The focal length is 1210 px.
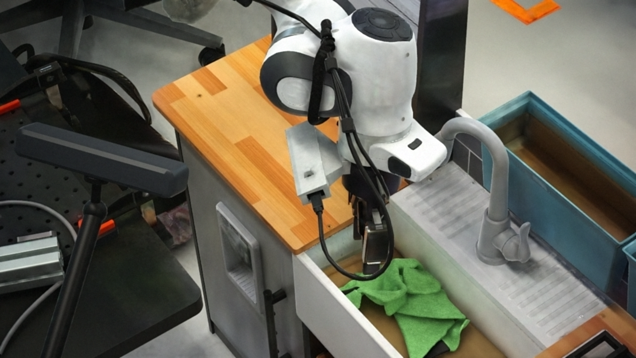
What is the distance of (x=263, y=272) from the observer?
1835 millimetres

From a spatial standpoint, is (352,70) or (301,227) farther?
(301,227)

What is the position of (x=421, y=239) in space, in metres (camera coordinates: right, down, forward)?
(0.144, 0.084, 1.680)

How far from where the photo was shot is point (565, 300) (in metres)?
1.565

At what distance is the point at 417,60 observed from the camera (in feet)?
5.122

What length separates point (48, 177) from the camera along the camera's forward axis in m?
1.522

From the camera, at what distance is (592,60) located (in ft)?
8.979

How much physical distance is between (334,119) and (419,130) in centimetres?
38.5

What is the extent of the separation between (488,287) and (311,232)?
9.99 inches

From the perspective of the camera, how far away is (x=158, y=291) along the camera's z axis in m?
1.407

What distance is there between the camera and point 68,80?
2.470m

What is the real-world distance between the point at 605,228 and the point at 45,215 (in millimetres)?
693

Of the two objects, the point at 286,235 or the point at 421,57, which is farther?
the point at 286,235

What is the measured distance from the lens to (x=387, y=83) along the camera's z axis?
53.59 inches

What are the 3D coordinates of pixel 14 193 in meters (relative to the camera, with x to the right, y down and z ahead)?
(-0.378, 0.018, 1.504)

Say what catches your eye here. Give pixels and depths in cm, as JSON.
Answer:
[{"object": "grey faucet component", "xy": [518, 248], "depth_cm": 155.6}, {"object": "grey cable", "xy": [2, 347], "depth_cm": 135.0}, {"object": "grey toy faucet", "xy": [497, 192], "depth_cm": 152.6}]

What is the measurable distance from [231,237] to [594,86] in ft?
3.666

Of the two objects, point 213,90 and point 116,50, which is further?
point 116,50
